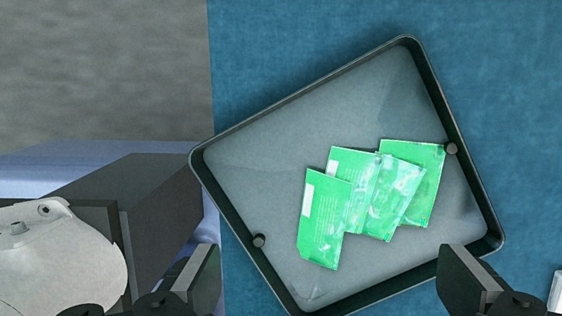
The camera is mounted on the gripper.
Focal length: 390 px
sideways offset the black tray at (352, 101) vs gripper
Report lengths in inches. Just the number. Use signs: + is right. 1.7
Does reaching the green sachet at (329, 195) mean moving the hand left or right? right
What's the straight-line gap from fingertip to point (415, 153)? Report lengths in inches. Just the number. 12.5
lateral delta fingertips to point (254, 273)
Report lengths in inches. Just the number. Positive means right. -3.0
does the gripper need to shift right to line up with point (403, 41) yes
Teleop check — nudging the hand 18 inches forward, would it still be short of the green sachet at (329, 195)? no
